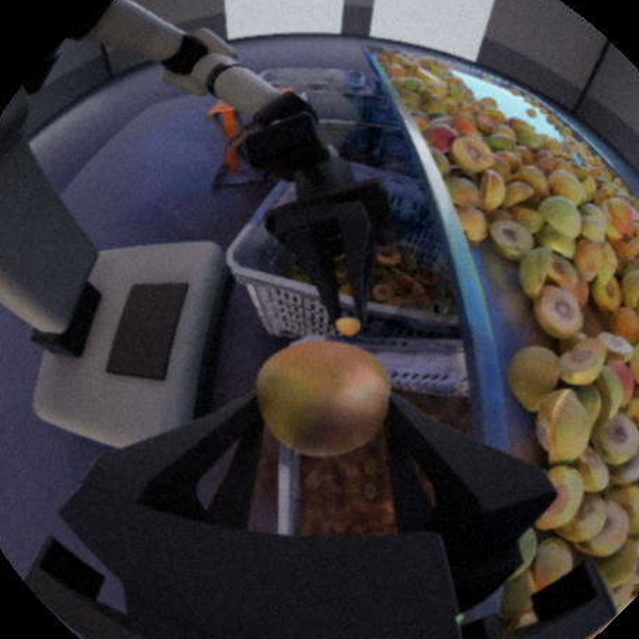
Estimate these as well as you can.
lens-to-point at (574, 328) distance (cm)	20.7
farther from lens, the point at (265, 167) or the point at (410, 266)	point at (410, 266)
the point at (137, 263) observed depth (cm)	54.2
